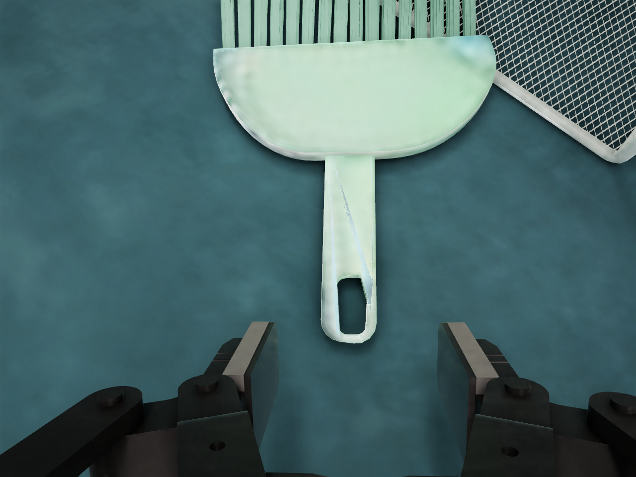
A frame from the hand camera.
**Question:** Work out how far the surface at [471, 189] is from the camera's viewpoint.
A: 43.8 cm
B: 22.0 cm
C: 31.0 cm
D: 15.6 cm
**Answer:** B

**Question:** Say how far the white wire mesh basket @ [534, 103] is from the surface at [471, 189].
A: 4.6 cm
B: 1.0 cm
C: 2.1 cm
**Answer:** A

**Question:** How far from the camera would you say the surface at [431, 367] is?
A: 20.8 cm
B: 34.1 cm
**Answer:** A

**Question:** Which one's further back, the surface at [5, 48] or the green dustpan brush @ [386, 92]?
A: the surface at [5, 48]
B: the green dustpan brush @ [386, 92]
**Answer:** A

**Question:** From the camera, how far is the white wire mesh basket @ [534, 103]?
A: 31.0 cm
B: 22.0 cm
**Answer:** B

**Question:** Work out how far the surface at [143, 247] is from the camera's viewpoint.
A: 36.9 cm
B: 22.5 cm
**Answer:** B

